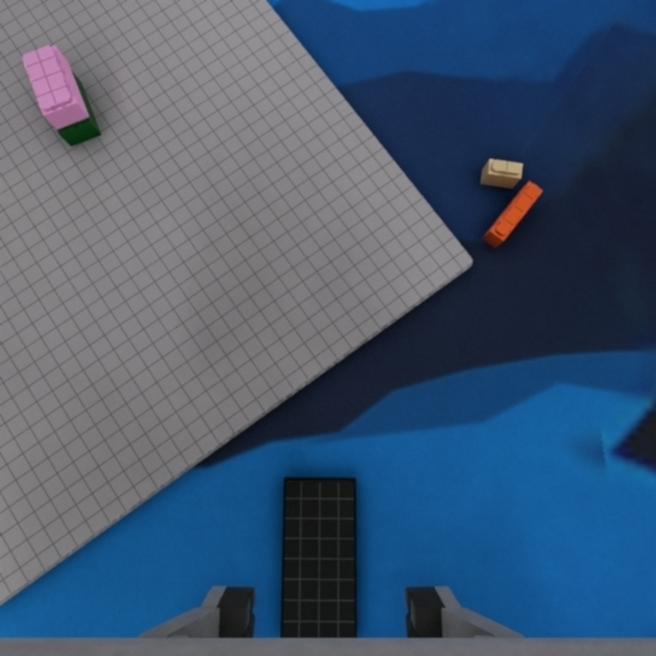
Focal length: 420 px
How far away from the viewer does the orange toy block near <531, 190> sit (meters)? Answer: 0.192 m.
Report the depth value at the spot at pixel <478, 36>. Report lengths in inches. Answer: 8.6 in.
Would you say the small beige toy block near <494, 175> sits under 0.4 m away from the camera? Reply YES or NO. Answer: YES.
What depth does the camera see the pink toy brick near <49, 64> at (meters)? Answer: 0.184 m.
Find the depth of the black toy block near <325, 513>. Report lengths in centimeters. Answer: 17.7 cm.
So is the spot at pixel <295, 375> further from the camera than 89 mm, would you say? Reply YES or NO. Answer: YES.
